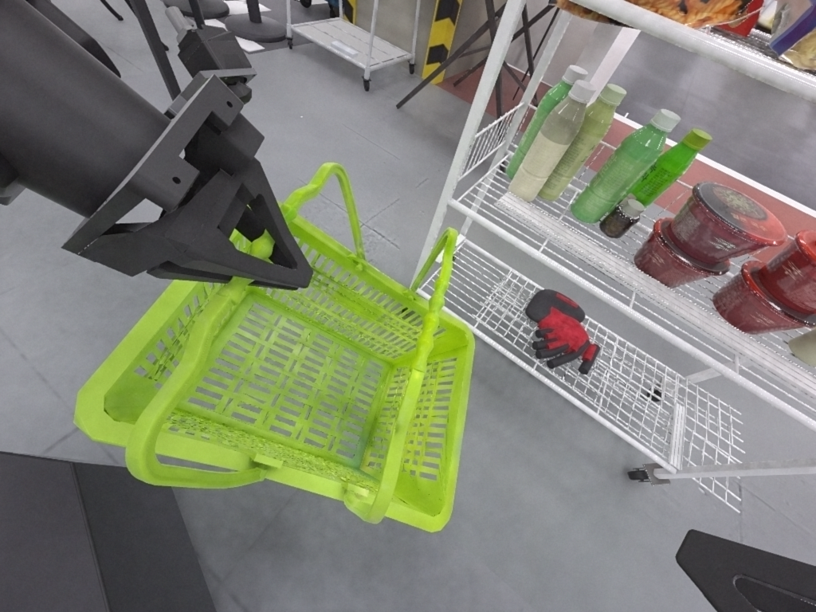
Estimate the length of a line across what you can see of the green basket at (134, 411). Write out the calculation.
Physical span ≈ 36.6 cm
Edge pixels: (150, 307), (472, 363)
Span in the image = sqrt((472 - 150)^2 + (363 - 307)^2) = 327 px
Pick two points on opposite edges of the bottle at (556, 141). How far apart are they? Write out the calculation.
Physical span ≈ 5.2 cm
Edge pixels: (539, 130), (567, 148)
Span in the image = sqrt((567 - 539)^2 + (148 - 130)^2) = 33 px
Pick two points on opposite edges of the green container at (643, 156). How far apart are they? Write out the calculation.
Physical span ≈ 5.8 cm
Edge pixels: (605, 161), (632, 184)
Span in the image = sqrt((632 - 605)^2 + (184 - 161)^2) = 35 px
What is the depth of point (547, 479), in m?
0.647
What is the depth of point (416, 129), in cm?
135.4
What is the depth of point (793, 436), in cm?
83.5
